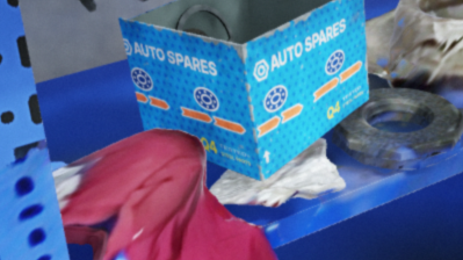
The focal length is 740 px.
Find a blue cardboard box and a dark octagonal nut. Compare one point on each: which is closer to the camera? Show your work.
Blue cardboard box: at (304, 81), depth ~ 57.5 cm
Dark octagonal nut: at (370, 137), depth ~ 64.7 cm
Comparison: 57.5 < 64.7
Closer: blue cardboard box
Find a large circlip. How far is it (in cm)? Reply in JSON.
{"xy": [205, 8], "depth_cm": 66.2}
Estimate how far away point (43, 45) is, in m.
0.923
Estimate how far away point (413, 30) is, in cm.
73.4
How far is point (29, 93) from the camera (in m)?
0.445
